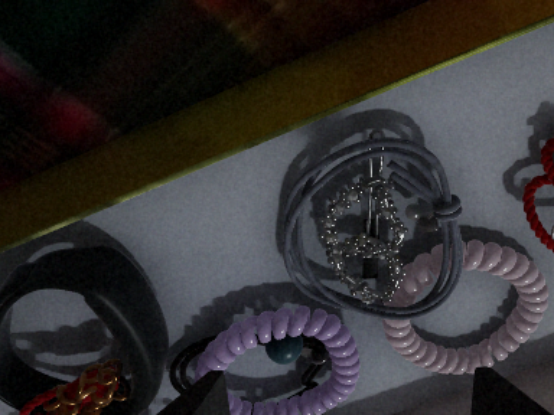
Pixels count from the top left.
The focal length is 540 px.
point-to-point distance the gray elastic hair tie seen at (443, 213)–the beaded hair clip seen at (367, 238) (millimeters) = 24
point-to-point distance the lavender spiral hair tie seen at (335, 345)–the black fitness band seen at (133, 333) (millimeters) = 59
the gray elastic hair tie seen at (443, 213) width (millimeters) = 47
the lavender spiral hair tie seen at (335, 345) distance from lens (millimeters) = 166
